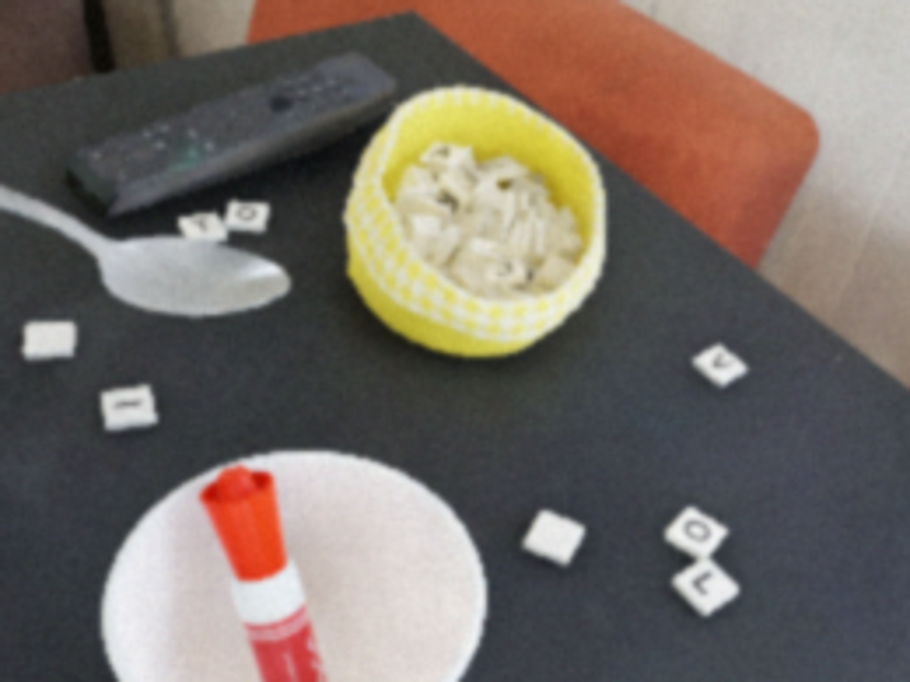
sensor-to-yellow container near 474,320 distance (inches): 18
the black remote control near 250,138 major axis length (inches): 7
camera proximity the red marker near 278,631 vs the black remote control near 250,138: red marker
